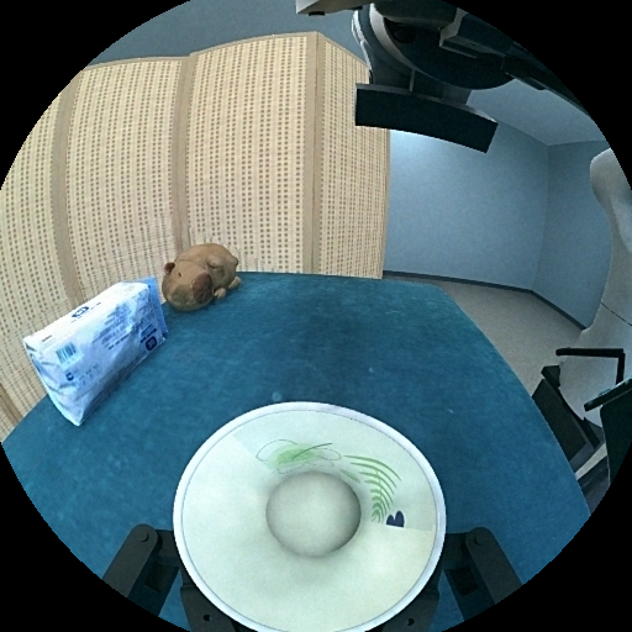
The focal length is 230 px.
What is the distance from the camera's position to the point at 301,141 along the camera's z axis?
2.009ft

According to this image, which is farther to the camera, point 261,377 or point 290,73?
point 290,73

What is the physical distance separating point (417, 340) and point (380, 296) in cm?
18.6

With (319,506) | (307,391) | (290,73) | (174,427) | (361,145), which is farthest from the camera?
(361,145)

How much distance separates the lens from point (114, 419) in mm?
176

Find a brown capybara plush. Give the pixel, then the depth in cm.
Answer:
[205,263], 43.2 cm

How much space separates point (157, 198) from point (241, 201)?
33.5 cm

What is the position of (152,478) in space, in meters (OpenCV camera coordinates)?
(-0.141, 0.140, 0.132)

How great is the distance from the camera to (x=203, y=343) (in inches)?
12.95

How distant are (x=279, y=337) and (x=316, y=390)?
0.126 m

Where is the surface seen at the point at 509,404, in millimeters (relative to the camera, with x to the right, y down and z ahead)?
(242, 111, 208)

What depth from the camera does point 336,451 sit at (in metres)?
0.084

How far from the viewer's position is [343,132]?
67.5 cm

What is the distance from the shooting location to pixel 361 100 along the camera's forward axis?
0.090 m

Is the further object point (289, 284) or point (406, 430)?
point (289, 284)

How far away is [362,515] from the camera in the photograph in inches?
3.58

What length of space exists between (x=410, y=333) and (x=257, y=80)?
0.926m

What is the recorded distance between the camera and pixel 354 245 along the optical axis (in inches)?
36.88
